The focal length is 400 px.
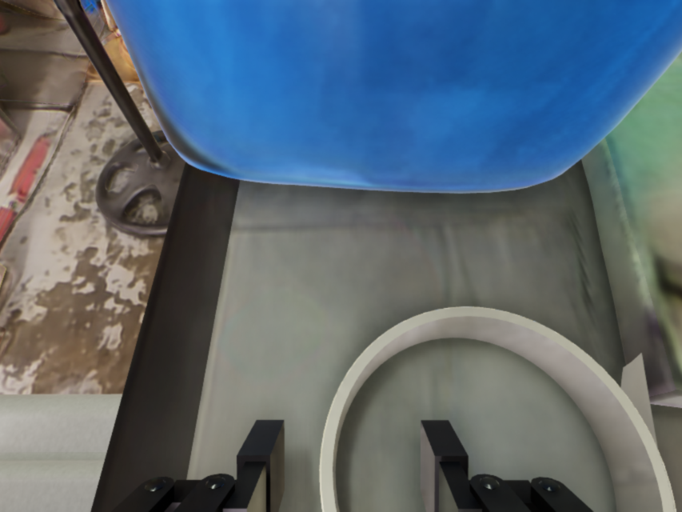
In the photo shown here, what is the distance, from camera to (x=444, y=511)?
0.251 ft

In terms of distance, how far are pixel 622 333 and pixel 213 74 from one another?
14.7cm

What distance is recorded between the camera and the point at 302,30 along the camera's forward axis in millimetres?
95

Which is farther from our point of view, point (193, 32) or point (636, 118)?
point (636, 118)

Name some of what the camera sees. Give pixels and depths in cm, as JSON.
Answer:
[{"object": "stand fan", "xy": [163, 173], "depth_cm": 117.2}, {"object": "cream masking tape roll", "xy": [630, 466], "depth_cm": 10.2}]

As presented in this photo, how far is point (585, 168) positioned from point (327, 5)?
0.429 ft

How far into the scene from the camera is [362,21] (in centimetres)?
9.2

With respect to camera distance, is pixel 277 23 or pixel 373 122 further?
pixel 373 122

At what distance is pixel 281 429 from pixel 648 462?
0.296 feet

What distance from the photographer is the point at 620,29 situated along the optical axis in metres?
0.087

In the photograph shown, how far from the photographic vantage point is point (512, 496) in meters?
0.067

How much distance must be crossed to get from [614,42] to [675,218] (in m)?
0.073

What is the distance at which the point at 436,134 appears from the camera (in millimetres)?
121

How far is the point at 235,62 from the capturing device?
104 mm

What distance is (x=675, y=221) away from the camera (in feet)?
0.423

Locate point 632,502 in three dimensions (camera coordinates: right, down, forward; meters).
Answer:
(0.075, 0.063, 0.100)

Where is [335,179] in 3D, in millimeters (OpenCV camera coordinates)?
(-2, -28, 145)
